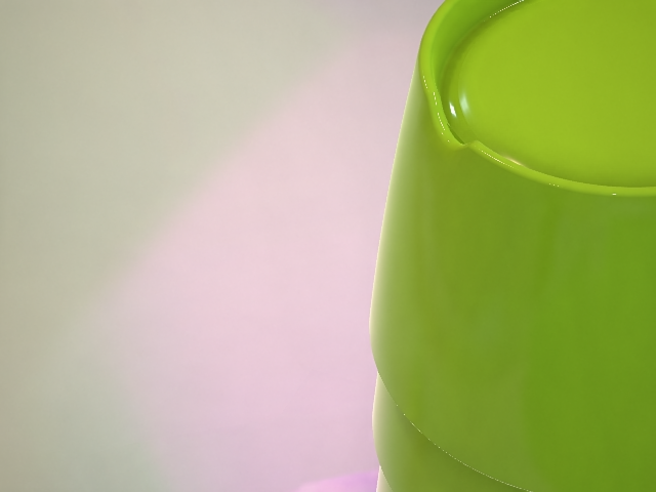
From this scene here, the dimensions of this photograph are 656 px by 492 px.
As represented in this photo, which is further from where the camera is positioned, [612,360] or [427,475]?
[427,475]

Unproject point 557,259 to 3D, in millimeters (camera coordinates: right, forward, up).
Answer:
(45, 430, -3)

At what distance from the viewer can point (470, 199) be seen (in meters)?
0.43

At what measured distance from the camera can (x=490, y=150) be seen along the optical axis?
429mm

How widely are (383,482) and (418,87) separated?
0.12 meters

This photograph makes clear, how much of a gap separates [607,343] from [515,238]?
29 millimetres

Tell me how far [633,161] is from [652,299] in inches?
1.10

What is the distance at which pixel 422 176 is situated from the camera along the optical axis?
448 millimetres

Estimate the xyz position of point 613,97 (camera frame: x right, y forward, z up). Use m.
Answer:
(0.059, 0.448, 0.031)

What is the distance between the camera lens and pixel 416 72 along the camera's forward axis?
451 millimetres

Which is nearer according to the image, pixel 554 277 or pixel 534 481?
pixel 554 277

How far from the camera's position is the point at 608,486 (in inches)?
18.10

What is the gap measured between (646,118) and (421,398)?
80 mm

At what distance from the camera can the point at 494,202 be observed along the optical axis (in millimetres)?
431

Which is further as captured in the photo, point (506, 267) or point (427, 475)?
point (427, 475)

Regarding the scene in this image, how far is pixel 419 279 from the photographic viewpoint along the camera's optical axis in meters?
0.46

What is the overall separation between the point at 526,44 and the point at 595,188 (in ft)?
0.18

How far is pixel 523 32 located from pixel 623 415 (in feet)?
0.28

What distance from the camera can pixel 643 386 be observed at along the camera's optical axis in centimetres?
44.3

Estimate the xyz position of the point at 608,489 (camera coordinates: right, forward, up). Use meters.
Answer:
(0.059, 0.460, -0.052)

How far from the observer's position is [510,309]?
44.1 cm
